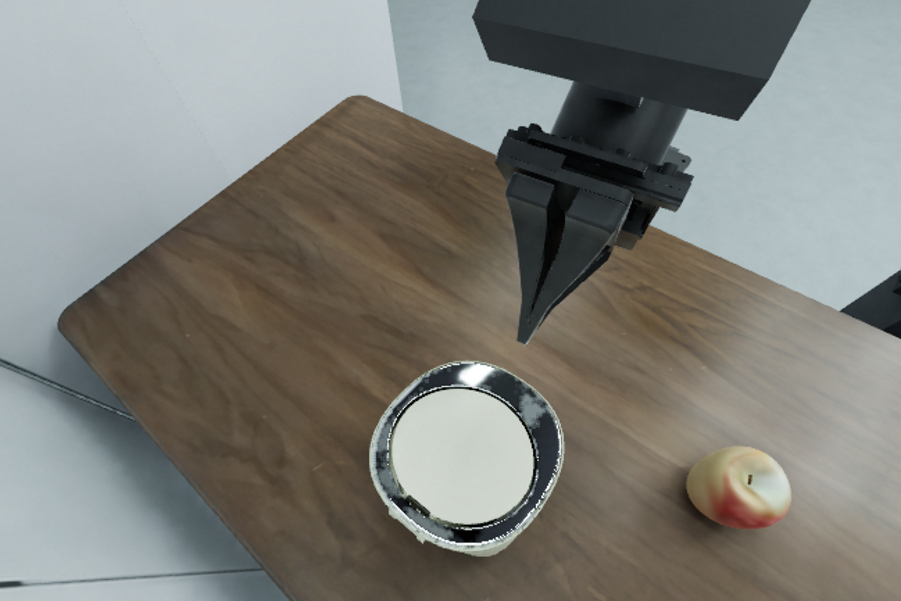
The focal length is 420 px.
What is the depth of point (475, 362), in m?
0.343
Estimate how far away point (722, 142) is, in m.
1.653
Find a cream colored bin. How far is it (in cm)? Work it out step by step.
Location: (490, 425)
Endpoints: (398, 396), (535, 516)
Size in the image = √((535 − 398)² + (516 − 396)²) = 182 px
Physical size ≈ 12.5 cm
Distance from the camera = focal length × physical size ÷ size in the image = 420 × 12.5 ÷ 182 = 28.8 cm
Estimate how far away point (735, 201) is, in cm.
150.6
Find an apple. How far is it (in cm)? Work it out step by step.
Location: (726, 482)
Endpoints: (739, 447), (739, 528)
Size in the image = 528 − 447 = 81 px
Physical size ≈ 6.6 cm
Distance from the camera = focal length × physical size ÷ size in the image = 420 × 6.6 ÷ 81 = 34.2 cm
